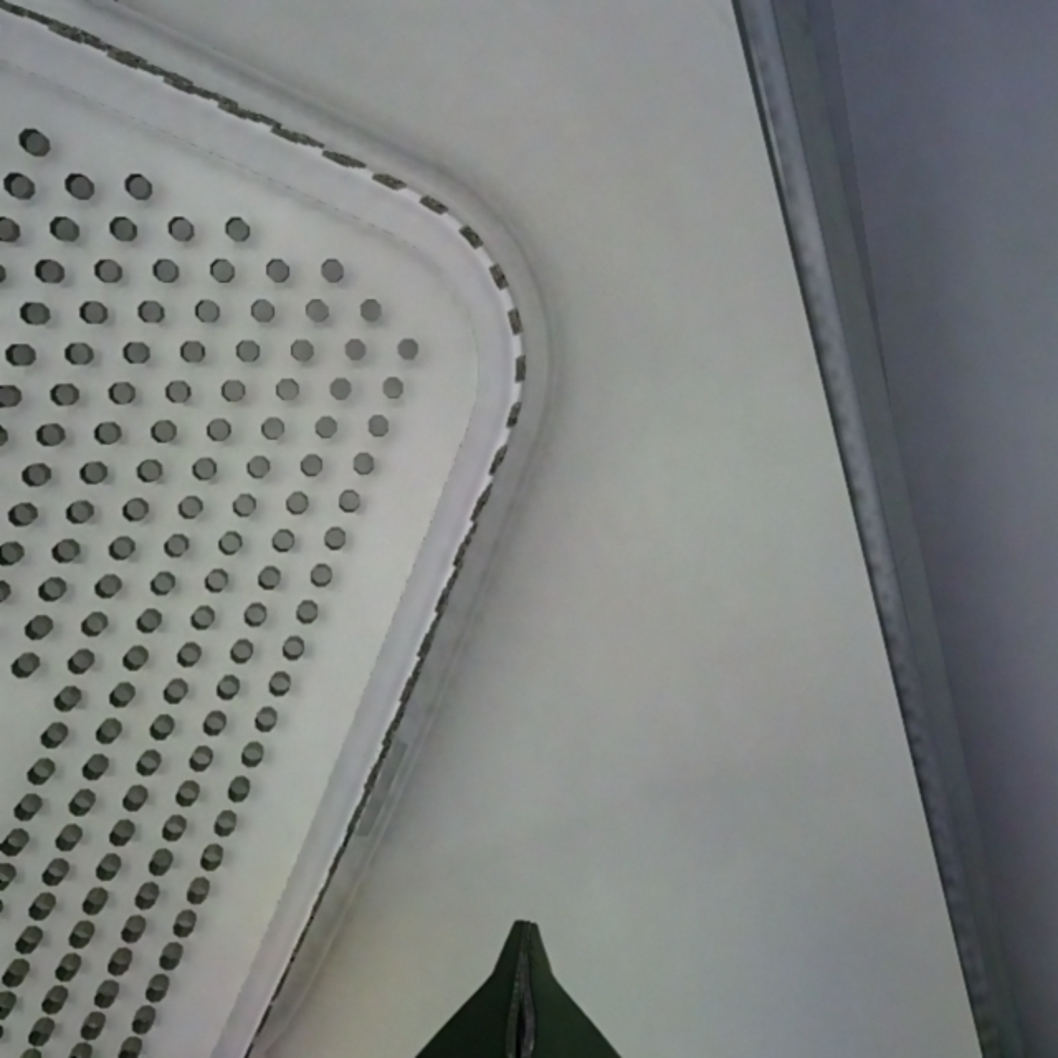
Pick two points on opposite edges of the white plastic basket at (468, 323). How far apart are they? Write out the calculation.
Actual size ~ 34.6 cm
Edge pixels: (279, 81), (279, 1036)
Size in pixels = 1036 - 81 = 955 px
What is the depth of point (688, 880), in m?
0.31
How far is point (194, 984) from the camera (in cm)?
19.3
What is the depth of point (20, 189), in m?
0.23
